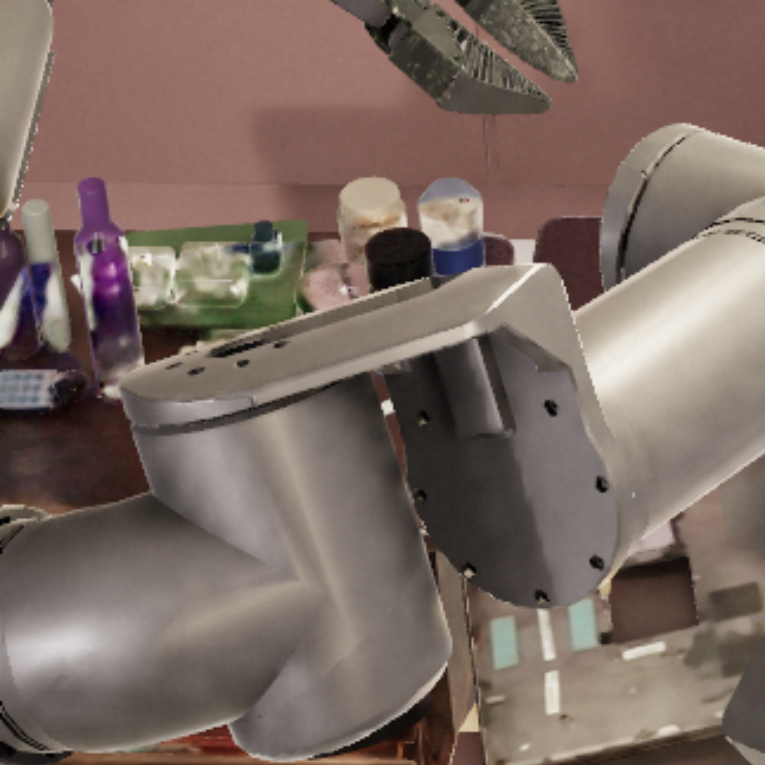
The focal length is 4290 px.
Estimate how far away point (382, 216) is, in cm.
310.9
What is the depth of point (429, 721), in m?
3.036
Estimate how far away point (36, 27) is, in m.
1.610
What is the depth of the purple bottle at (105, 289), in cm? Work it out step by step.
Physical span ≈ 3.6 cm
Edge pixels: (81, 293), (132, 285)
Span in pixels = √((132 − 81)² + (293 − 285)²) = 52 px
Distance from the camera = focal length × physical span / span in pixels = 4290 × 3.6 / 52 = 297.0 cm
